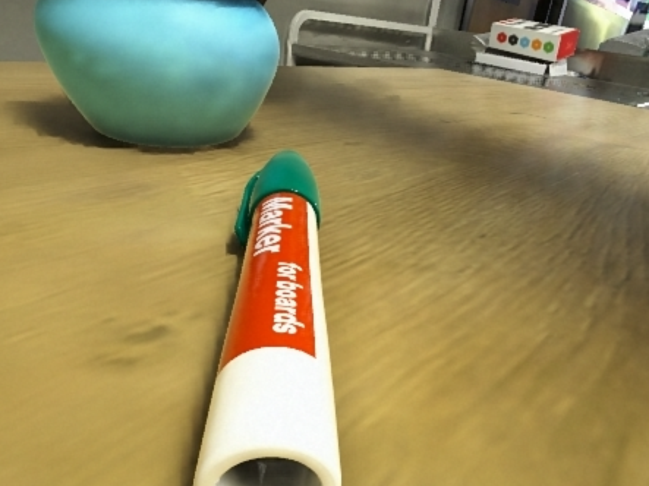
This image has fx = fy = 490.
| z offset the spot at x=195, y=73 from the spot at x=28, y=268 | 7.1 cm |
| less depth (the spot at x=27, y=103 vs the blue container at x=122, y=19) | The blue container at x=122, y=19 |
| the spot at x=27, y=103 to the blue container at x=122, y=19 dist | 11.8 cm |
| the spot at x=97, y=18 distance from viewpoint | 17.8 cm |
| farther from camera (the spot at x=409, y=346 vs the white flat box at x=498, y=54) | The white flat box at x=498, y=54 |
